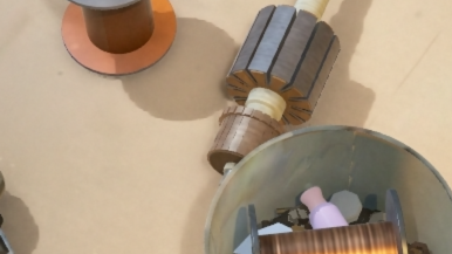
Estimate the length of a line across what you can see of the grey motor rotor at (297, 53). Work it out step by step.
Real size ≈ 4.5 cm
Edges: (248, 32), (332, 68)
Apparent size = sqrt((332 - 248)^2 + (68 - 32)^2) = 91 px
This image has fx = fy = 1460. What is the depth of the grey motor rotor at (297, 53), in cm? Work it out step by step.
Distance = focal length * real size / apparent size = 1460 * 4.5 / 91 = 72.2 cm
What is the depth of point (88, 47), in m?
0.753
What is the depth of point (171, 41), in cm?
75.8
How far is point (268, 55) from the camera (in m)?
0.707
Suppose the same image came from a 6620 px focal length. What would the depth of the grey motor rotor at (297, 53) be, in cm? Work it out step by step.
Distance = focal length * real size / apparent size = 6620 * 4.5 / 91 = 327.4 cm
